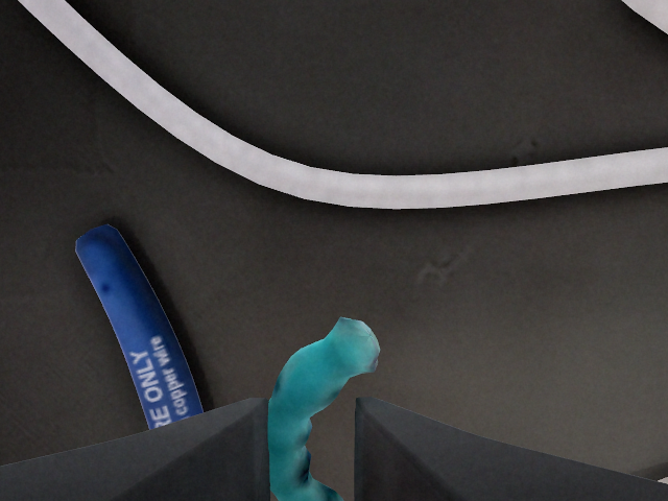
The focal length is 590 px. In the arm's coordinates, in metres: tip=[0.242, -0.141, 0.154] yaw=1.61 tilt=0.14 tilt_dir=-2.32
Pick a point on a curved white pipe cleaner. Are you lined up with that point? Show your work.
Curved white pipe cleaner: at (151, 100)
Where the gripper would land: (342, 331)
Offset right in the picture ~ -0.038 m
Offset up in the picture ~ 0.051 m
Picture right, in the arm's axes = (cos(yaw), sin(yaw)) = (cos(1.61), sin(1.61)) = (-0.039, 0.999)
Picture up, in the arm's axes = (-sin(yaw), cos(yaw)) = (-0.999, -0.039)
Move = offset right * picture right + offset up * picture up = -0.038 * (-0.039, 0.999) + 0.051 * (-0.999, -0.039) = (-0.049, -0.040) m
Goal = tip + move = (0.242, -0.141) + (-0.049, -0.040) = (0.193, -0.181) m
Distance to move = sqrt((-0.049)**2 + (-0.040)**2) = 0.063 m
Lined up (within 0.02 m)? 0.063 >= 0.02, so no
